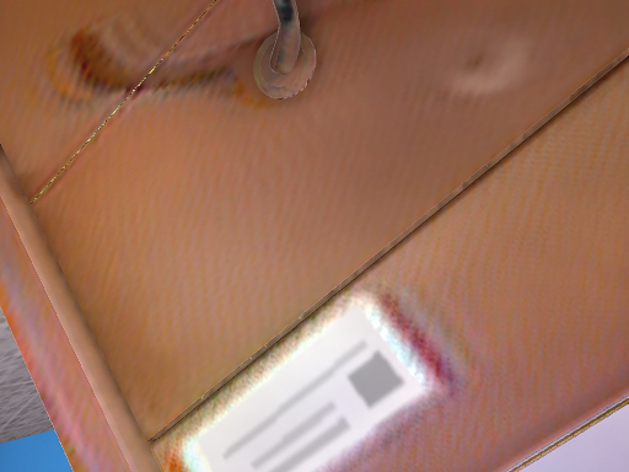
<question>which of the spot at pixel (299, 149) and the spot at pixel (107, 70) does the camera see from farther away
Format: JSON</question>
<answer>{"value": "spot at pixel (107, 70)"}</answer>
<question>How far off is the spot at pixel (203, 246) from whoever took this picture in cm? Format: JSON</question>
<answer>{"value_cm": 22.2}</answer>
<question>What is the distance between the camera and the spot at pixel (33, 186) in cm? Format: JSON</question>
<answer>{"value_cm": 26.5}</answer>
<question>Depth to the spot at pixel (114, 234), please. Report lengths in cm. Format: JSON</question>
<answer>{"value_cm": 24.2}</answer>
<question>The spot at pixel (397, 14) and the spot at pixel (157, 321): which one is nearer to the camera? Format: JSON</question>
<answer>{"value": "spot at pixel (397, 14)"}</answer>
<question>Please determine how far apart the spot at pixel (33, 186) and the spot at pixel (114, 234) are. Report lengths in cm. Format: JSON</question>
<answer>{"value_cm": 5.2}</answer>
